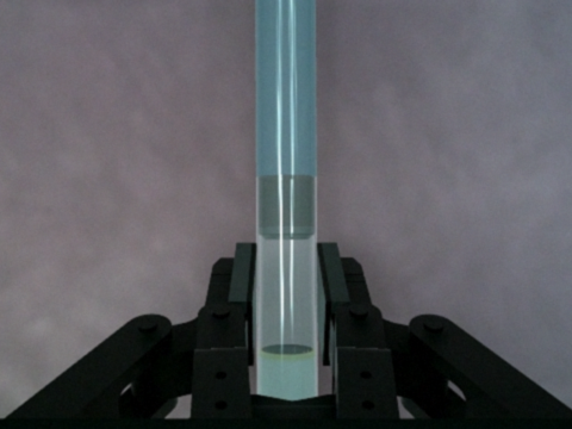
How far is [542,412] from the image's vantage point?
0.425 feet

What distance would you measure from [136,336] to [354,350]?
0.05m

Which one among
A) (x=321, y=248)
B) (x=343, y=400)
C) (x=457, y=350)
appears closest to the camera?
(x=343, y=400)

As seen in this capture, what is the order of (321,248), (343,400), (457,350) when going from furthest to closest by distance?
1. (321,248)
2. (457,350)
3. (343,400)

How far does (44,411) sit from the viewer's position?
128 millimetres

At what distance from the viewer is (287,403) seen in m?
0.13

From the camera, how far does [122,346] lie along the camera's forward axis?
0.15 metres

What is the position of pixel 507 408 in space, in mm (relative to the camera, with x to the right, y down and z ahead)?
(46, 41, 131)

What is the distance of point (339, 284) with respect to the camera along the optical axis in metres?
0.18

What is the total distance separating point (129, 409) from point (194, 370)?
35mm

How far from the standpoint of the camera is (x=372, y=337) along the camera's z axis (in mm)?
152

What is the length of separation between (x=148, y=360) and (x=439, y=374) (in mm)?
72

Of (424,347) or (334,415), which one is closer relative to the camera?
(334,415)

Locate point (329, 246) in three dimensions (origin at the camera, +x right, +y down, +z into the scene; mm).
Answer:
(14, 10, 196)

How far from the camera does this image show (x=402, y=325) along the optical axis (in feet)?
0.54

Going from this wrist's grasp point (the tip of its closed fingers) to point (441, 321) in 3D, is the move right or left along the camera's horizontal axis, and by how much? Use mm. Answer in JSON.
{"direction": "right", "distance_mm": 39}

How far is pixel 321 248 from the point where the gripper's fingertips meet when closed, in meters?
0.01

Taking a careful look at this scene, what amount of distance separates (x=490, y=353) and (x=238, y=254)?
0.08m

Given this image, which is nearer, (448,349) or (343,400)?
(343,400)

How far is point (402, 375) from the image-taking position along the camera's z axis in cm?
15.8

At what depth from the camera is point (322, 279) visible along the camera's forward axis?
17.8cm

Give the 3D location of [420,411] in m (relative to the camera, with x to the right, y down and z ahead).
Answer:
(0.034, 0.050, 0.158)

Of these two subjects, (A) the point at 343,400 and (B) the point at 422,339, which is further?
(B) the point at 422,339

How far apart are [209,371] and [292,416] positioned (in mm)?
20

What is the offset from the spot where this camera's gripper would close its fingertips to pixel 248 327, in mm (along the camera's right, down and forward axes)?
(-11, 11, -28)
